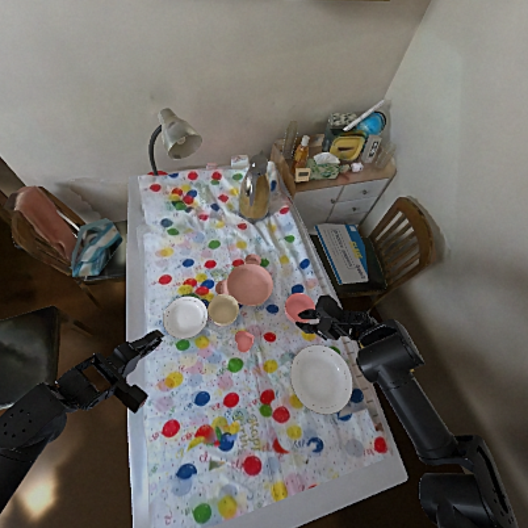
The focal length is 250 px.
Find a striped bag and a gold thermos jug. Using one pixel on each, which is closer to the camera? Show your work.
Striped bag: pixel (105, 235), depth ≈ 128.0 cm
Gold thermos jug: pixel (251, 202), depth ≈ 97.8 cm
Depths: 97.8 < 128.0
Closer to the camera: gold thermos jug
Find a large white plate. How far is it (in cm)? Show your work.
Position in the image: (325, 368)
Edges: (299, 401), (342, 358)
Apparent span = sqrt((342 - 299)^2 + (401 - 358)^2) = 61 px
Real span ≈ 19.8 cm
Distance = focal length * real span / apparent span = 250 * 19.8 / 61 = 81.1 cm
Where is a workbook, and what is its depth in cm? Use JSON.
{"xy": [350, 264], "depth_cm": 142.4}
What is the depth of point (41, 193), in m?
1.131
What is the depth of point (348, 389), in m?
0.776
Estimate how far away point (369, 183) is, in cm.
135.3
